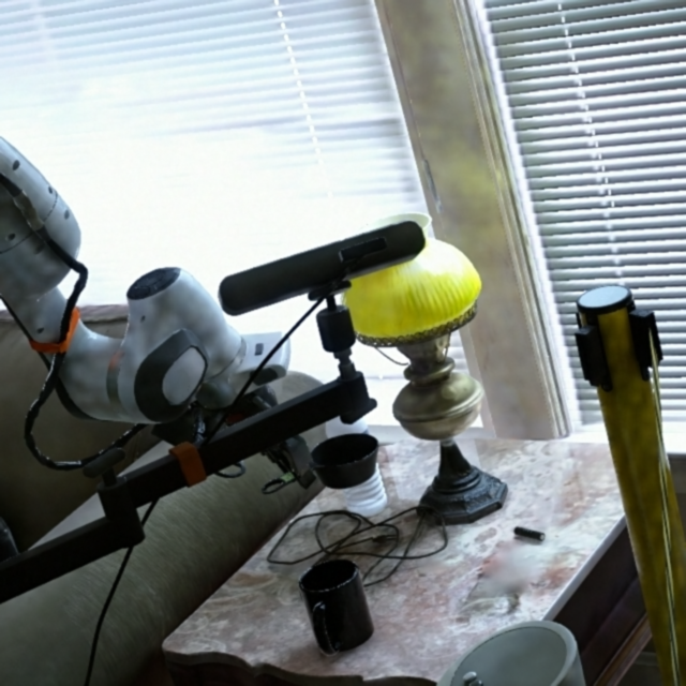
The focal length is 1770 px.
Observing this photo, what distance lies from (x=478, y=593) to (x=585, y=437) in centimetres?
53.7

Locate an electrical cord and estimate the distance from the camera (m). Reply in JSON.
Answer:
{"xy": [348, 513], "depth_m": 2.694}

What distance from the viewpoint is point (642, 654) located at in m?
2.994

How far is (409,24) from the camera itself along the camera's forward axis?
105.51 inches

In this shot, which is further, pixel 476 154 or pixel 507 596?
pixel 476 154

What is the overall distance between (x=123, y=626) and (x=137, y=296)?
62.2 centimetres

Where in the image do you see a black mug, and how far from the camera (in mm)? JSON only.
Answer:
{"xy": [330, 621], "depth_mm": 2327}

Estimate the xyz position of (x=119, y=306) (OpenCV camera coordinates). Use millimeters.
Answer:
(-363, -60, 2884)

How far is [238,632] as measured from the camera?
8.085ft

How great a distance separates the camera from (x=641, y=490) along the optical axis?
2064 mm

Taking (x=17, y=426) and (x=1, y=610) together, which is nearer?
(x=1, y=610)

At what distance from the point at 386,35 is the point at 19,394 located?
810mm

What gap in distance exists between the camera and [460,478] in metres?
2.614

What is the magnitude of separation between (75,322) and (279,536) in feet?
2.503

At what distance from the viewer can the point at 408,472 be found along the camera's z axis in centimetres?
280.0

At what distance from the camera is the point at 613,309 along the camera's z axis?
1975mm

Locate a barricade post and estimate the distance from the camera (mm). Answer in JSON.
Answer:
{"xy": [643, 342], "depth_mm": 1983}

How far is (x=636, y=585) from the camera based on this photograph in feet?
8.537

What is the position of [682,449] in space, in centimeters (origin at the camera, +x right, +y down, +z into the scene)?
(52.3, 16.4, 273.5)

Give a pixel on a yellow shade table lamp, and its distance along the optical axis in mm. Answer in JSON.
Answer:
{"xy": [431, 402], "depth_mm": 2538}

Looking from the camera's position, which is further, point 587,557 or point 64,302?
point 587,557
